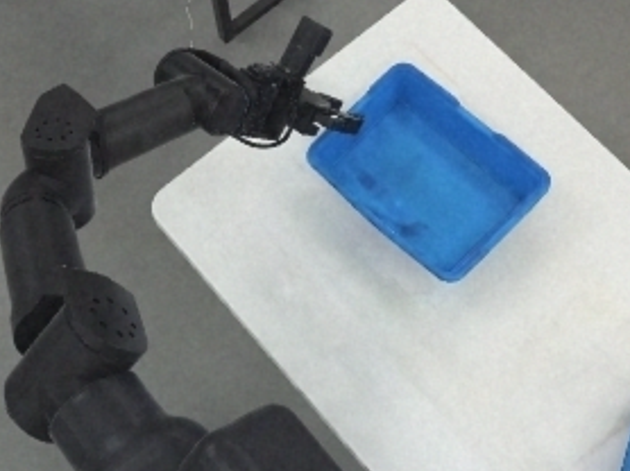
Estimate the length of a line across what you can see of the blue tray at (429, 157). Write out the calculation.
True size ≈ 32.2 cm
Edges: (353, 105), (504, 237)
Size in pixels = √((504 − 353)² + (237 − 105)²) = 201 px
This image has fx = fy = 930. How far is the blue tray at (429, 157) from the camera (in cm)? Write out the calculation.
Depth = focal length × true size ÷ size in pixels = 930 × 32.2 ÷ 201 = 149.0 cm
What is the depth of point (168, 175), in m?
2.40
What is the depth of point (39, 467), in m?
2.23
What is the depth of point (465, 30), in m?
1.60
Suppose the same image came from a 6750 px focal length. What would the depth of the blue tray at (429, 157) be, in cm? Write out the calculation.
Depth = focal length × true size ÷ size in pixels = 6750 × 32.2 ÷ 201 = 1081.3 cm
